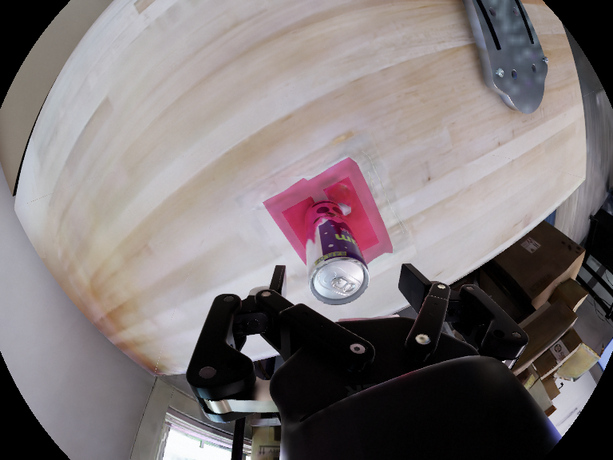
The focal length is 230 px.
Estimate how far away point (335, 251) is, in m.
0.18
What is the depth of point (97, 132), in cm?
22.6
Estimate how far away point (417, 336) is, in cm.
7.0
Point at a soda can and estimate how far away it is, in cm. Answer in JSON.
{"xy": [334, 271], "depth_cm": 17.8}
